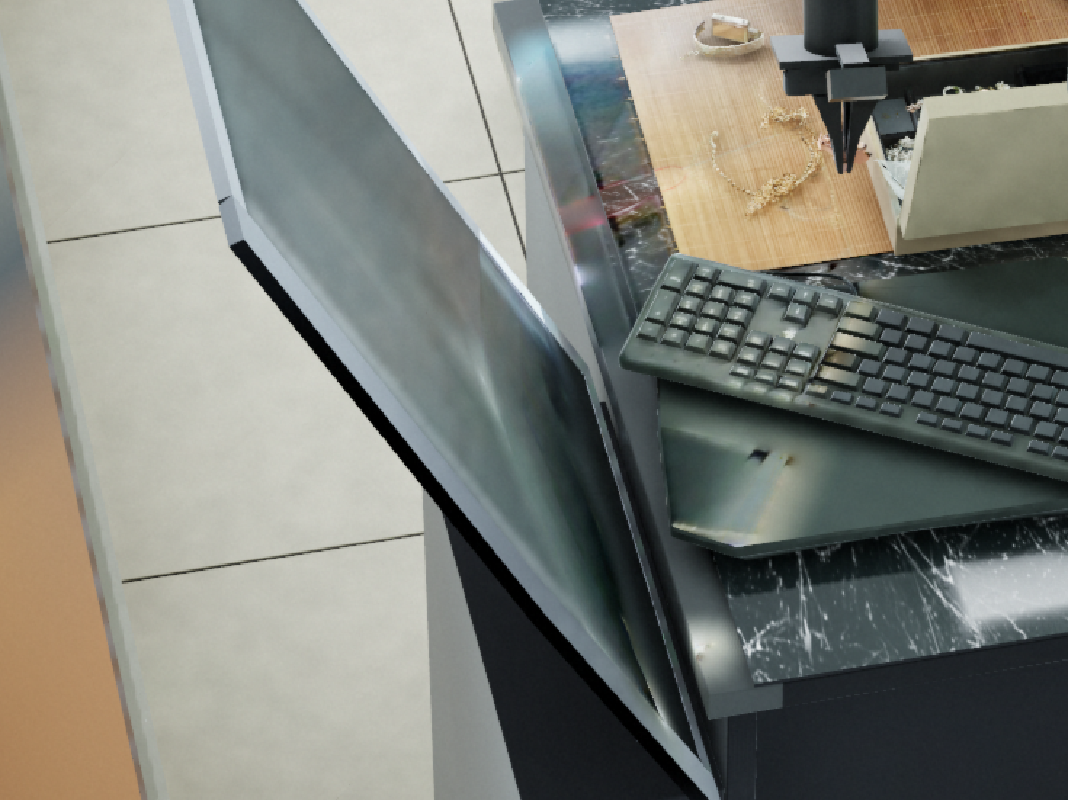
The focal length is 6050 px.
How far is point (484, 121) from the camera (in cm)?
585.4
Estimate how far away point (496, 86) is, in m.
5.887
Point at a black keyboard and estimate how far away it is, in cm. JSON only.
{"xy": [797, 368], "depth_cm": 449.2}
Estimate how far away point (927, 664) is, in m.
4.359
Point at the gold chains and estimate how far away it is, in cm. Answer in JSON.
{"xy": [791, 186], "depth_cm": 468.7}
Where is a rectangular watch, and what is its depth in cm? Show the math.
Pixel: (722, 26)
Opposite edges: (693, 34), (763, 34)
Span in the image = 763 - 693 = 70 px
True span ~ 5.6 cm
Depth = focal length * true span / span in the image = 6050 * 5.6 / 70 = 484.0 cm
